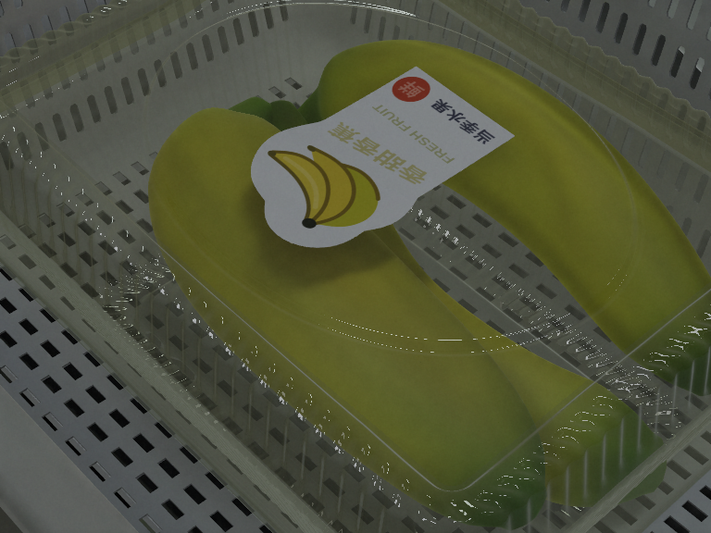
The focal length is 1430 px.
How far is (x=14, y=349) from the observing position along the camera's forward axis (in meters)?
0.44

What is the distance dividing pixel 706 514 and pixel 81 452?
180 mm

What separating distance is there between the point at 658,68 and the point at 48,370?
0.684ft

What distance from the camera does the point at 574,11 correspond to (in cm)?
45.7

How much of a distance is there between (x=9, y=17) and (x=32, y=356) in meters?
0.11

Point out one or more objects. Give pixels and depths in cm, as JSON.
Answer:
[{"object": "banana package", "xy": [337, 154], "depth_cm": 37.1}]

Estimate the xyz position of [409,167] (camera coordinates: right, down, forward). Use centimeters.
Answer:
(1.4, -2.5, 36.8)

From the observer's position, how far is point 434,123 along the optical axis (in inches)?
14.93

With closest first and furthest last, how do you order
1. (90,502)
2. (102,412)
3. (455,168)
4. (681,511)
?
(90,502) → (455,168) → (681,511) → (102,412)

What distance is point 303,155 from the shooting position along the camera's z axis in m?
0.37

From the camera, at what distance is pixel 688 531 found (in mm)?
403

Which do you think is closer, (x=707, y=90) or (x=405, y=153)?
(x=405, y=153)

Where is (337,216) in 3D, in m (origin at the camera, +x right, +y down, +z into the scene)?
(-0.004, -0.012, 0.355)

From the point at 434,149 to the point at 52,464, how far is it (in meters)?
0.14

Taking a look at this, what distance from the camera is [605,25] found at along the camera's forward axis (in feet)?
1.47

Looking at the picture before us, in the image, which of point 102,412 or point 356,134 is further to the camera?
point 102,412

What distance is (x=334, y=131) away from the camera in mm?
377

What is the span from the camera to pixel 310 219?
0.35 metres
